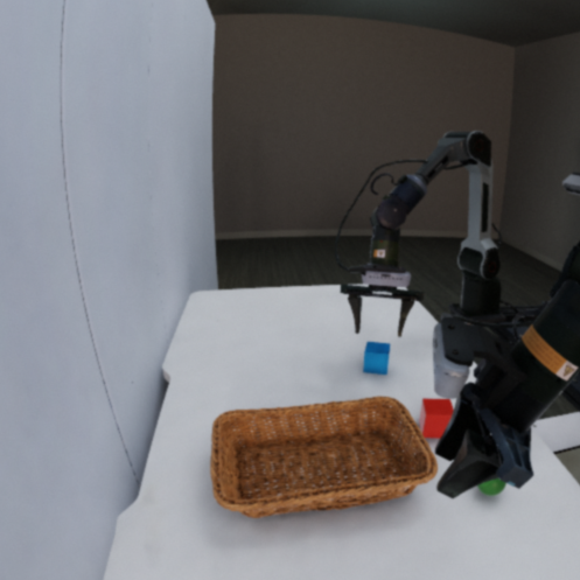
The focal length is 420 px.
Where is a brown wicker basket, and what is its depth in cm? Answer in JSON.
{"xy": [229, 472], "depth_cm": 54.8}
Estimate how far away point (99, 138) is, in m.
0.508
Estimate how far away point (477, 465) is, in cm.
34.3
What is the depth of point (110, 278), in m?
0.587
